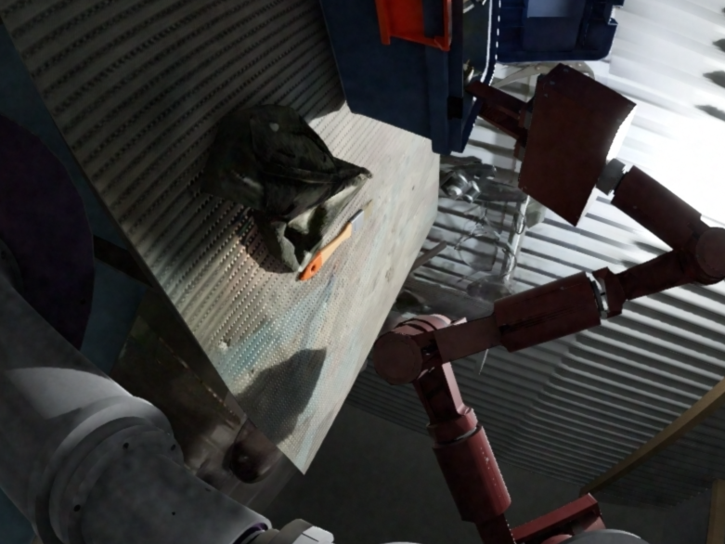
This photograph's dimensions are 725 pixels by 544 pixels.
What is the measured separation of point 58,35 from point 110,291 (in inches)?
42.32

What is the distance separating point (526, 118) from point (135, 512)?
18.22 inches

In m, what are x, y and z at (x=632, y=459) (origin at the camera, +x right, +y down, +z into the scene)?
(1.252, 0.884, 1.601)

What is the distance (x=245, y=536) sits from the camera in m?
0.287

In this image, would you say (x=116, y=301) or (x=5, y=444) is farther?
(x=116, y=301)

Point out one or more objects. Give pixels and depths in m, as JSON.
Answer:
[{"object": "orange handled paintbrush", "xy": [325, 251], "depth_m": 0.500}, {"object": "dark cloth", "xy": [306, 193], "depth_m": 0.343}]

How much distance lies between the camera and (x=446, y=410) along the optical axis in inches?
20.81

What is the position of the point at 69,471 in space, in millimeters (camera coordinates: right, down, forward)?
(-204, 135, 227)

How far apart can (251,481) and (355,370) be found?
1.810 feet

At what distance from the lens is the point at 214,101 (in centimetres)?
26.8

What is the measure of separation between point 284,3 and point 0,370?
1.240 feet

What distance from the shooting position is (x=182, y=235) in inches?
11.19

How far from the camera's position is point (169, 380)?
106.8cm

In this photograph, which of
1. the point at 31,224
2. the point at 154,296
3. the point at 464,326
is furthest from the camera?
the point at 154,296

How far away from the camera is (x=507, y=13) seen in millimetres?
428

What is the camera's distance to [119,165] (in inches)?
8.45

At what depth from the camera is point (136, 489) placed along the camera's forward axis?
0.790 ft

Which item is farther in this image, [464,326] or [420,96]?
[464,326]
